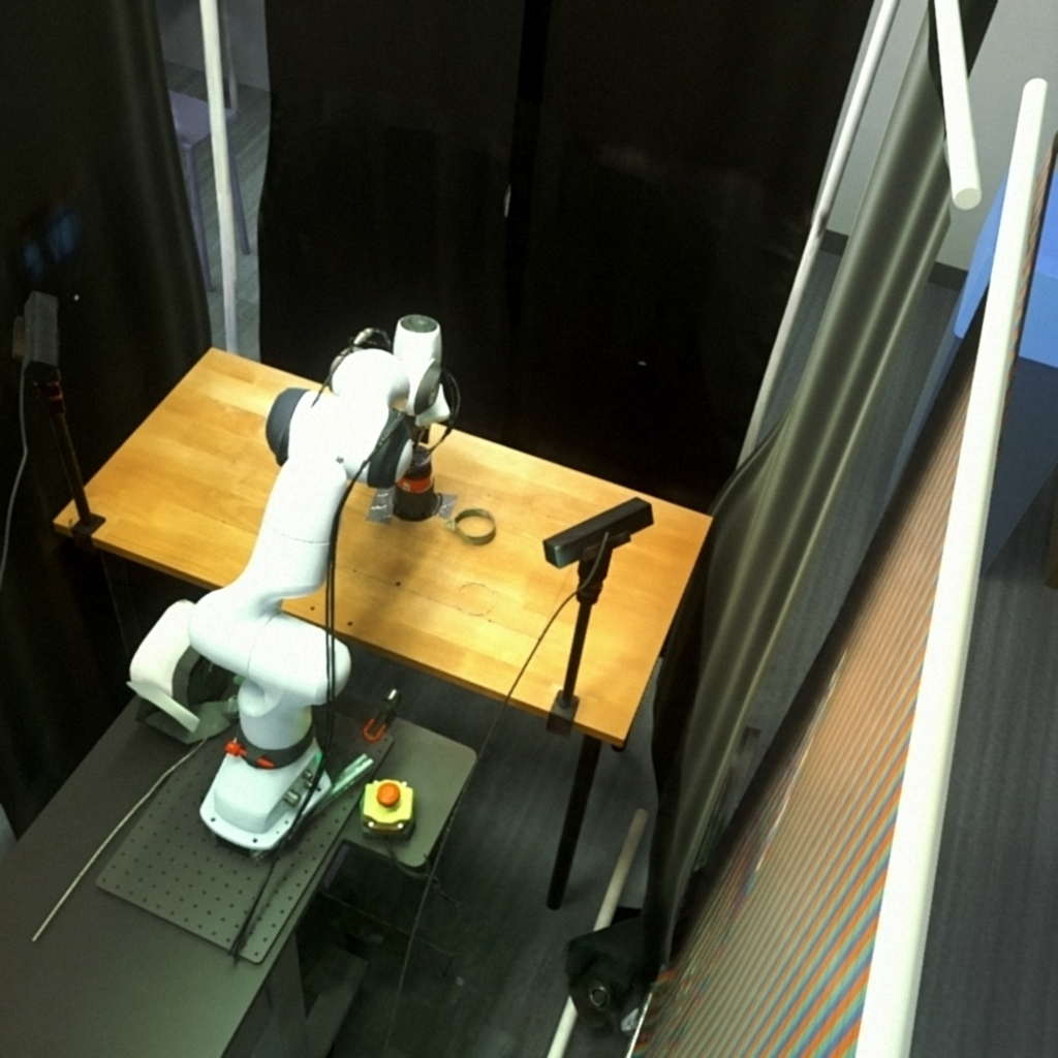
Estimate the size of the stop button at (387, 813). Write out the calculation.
True size ≈ 9.1 cm
Opposite edges: (387, 780), (387, 835)
Apparent size = 835 − 780 = 55 px
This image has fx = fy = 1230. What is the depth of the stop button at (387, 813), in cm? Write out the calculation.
Distance from the camera = focal length × true size / apparent size = 1230 × 9.1 / 55 = 203.5 cm
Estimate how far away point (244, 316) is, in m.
4.211
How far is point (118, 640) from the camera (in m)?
2.974
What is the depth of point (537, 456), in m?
3.092
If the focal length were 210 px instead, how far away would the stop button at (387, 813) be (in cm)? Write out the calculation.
Distance from the camera = focal length × true size / apparent size = 210 × 9.1 / 55 = 34.7 cm
